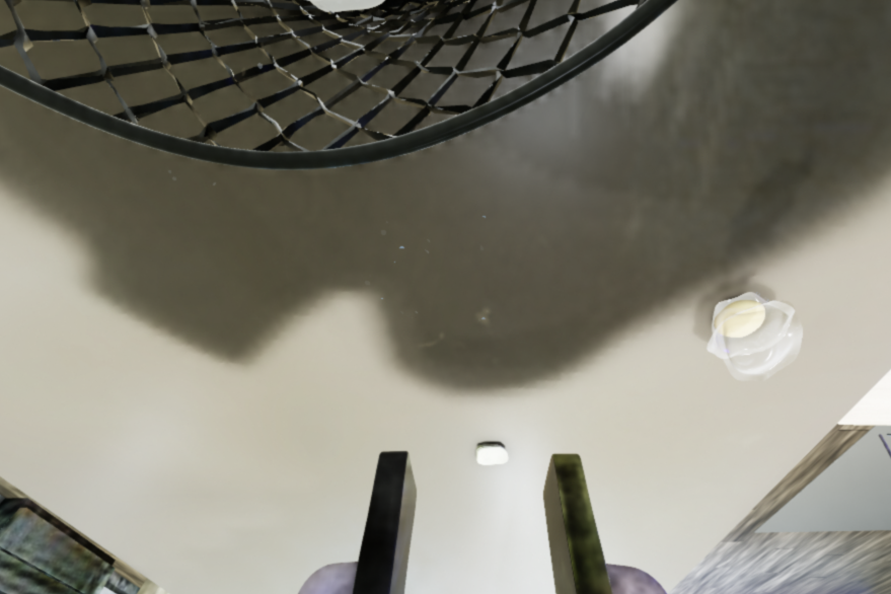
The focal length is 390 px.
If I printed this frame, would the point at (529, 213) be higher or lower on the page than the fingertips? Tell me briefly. The point at (529, 213) is higher in the frame.
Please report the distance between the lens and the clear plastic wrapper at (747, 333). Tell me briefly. Looks like 0.188 m.
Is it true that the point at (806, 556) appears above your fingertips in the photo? No.
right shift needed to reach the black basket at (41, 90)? No.
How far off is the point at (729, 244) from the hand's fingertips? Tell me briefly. Around 0.173 m to the point at (729, 244).
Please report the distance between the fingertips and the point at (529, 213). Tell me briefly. 0.122 m from the fingertips.
